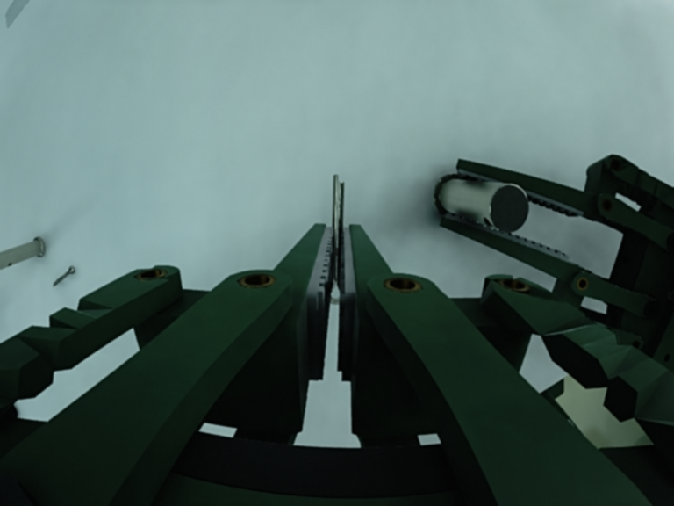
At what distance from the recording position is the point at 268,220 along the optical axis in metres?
0.17

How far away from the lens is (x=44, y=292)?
18.9 centimetres

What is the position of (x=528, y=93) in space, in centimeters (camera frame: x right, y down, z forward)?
(12.4, -10.3, 15.1)

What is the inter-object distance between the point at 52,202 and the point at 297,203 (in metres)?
0.21

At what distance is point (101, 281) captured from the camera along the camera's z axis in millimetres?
185

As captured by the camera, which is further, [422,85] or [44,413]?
[44,413]

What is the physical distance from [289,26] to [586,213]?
0.19 m

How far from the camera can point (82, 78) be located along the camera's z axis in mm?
146

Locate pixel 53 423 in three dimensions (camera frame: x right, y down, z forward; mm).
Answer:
(-22, 13, 13)

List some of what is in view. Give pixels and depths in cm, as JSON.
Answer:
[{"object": "silver metal pin", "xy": [451, 197], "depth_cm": 14.6}]

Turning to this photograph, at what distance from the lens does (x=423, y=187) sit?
168 millimetres

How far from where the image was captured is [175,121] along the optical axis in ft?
0.52

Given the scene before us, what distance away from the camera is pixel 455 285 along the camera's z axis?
0.18 m

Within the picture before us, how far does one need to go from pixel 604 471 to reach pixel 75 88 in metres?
0.29

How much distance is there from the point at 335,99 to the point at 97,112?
0.17 meters

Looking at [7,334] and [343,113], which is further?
[7,334]

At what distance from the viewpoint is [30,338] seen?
2.2cm
